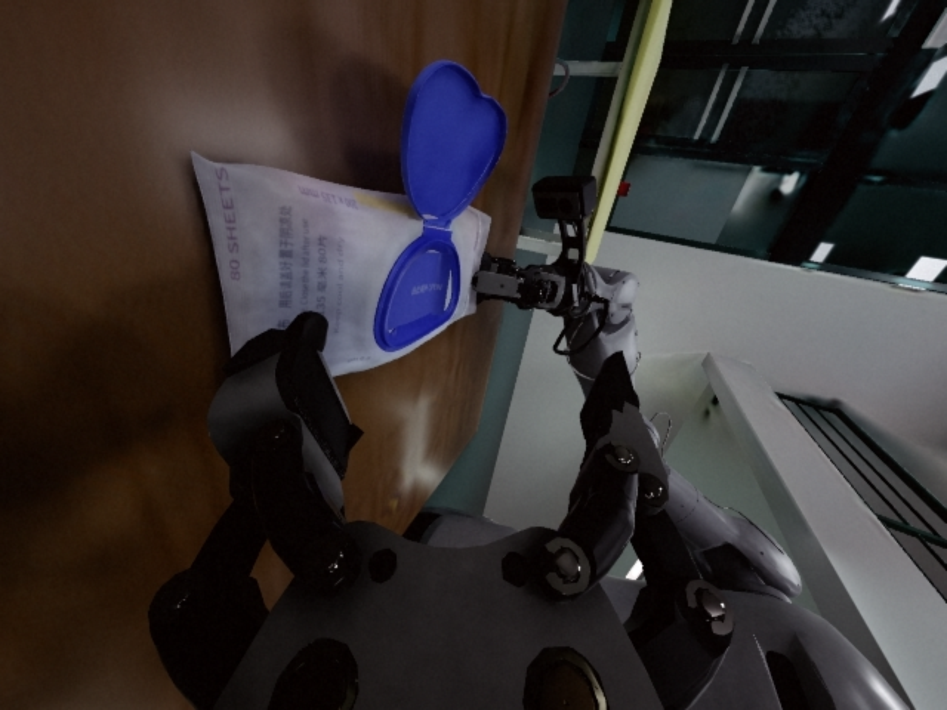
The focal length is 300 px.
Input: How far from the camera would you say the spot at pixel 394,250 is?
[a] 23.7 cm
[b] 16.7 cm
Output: [b]
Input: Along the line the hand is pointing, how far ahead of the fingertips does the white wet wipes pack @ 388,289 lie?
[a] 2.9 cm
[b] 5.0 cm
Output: [b]
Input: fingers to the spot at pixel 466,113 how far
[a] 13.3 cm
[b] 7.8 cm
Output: [a]
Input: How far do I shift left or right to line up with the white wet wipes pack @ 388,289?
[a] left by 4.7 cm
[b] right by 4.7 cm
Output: [a]
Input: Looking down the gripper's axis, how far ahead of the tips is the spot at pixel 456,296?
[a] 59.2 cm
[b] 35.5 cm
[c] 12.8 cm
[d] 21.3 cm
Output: [c]
